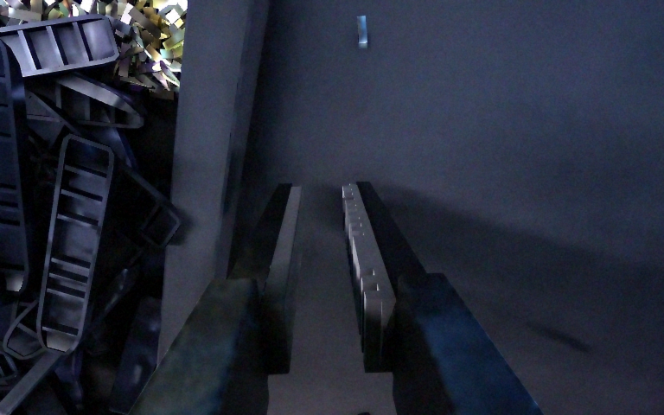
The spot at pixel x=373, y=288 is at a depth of 5.1 cm.
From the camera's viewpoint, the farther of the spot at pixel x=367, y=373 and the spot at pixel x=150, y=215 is the spot at pixel x=367, y=373.
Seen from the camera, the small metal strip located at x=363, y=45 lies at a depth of 10.3 cm.
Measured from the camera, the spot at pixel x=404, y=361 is 4.3 cm away.
